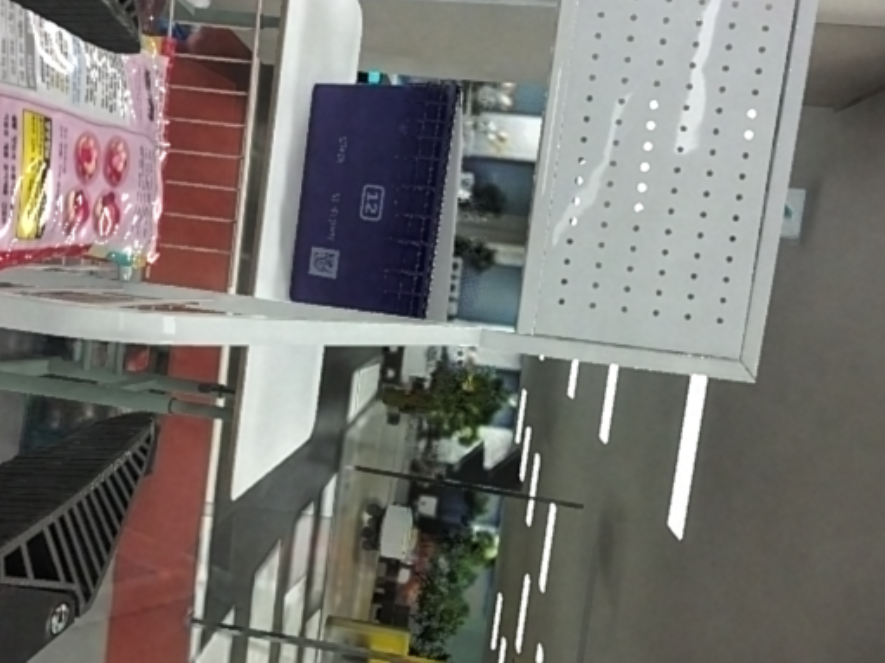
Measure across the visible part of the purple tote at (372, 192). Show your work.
True span ~ 36.3 cm
Opposite edges: (301, 185), (457, 202)
Span in the image = sqrt((457 - 301)**2 + (202 - 185)**2) = 157 px
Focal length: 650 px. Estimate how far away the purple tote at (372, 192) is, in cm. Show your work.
Distance = focal length * true span / span in the image = 650 * 36.3 / 157 = 150.3 cm
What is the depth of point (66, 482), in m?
0.14
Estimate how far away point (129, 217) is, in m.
0.47
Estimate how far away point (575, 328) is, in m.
0.52
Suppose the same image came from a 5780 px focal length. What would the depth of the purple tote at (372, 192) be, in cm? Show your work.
Distance = focal length * true span / span in the image = 5780 * 36.3 / 157 = 1336.4 cm
